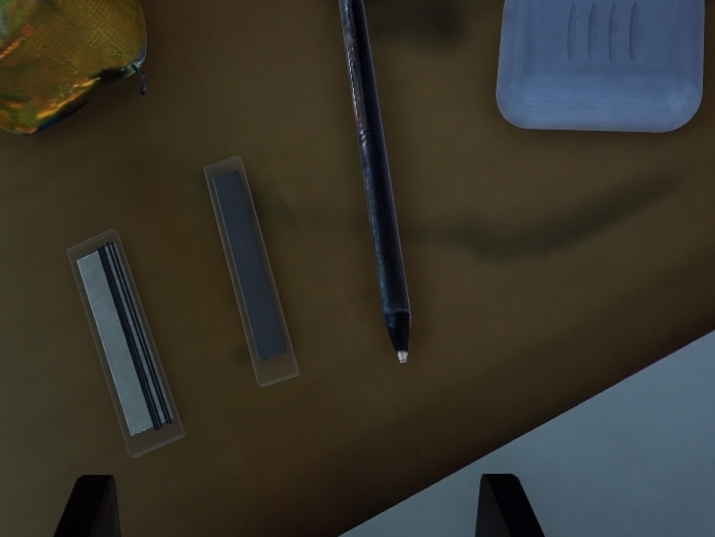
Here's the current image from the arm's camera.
Operator: Measure the dark pen located at (362,63) to the point at (555,13), straight line. In inches, please.
Robot: Approximately 2.2 inches.
Operator: I'm wondering how far the small clear rectangular strip located at (120,311) is from the point at (677,461). In inches, please.
Robot: Approximately 5.9 inches.
Operator: Which one is more distant from the lens: the point at (555,13) or the point at (709,461)?
Robot: The point at (555,13).
Operator: Depth of the point at (589,439) from the viewer in inches?
Robot: Approximately 7.8 inches.
Operator: If I'm looking through this camera, how far away is the dark pen located at (362,63) in inches?
Robot: Approximately 9.6 inches.
Operator: At what distance from the camera does the point at (505,491) appear in inches?
Robot: Approximately 6.0 inches.
Operator: Camera-to-point at (678,465) range in inches?
Robot: Approximately 7.6 inches.
Operator: Which is at less depth: the point at (677,461) or the small clear rectangular strip located at (120,311)?
Robot: The point at (677,461).
